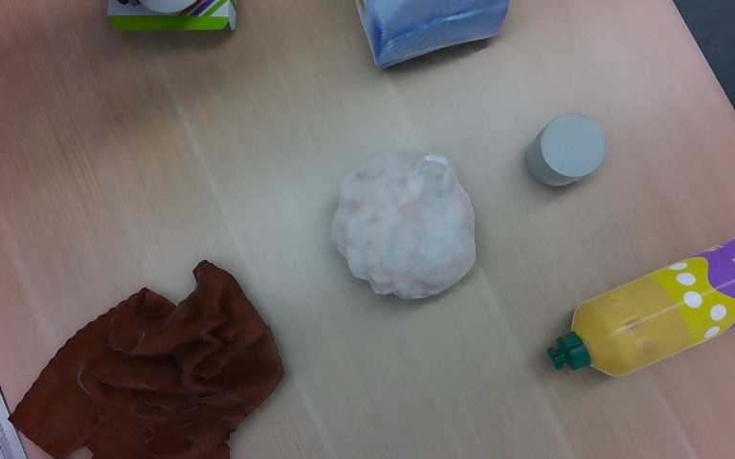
**is the bath puff thinner than 200 millimeters across
Return a boolean.**
True

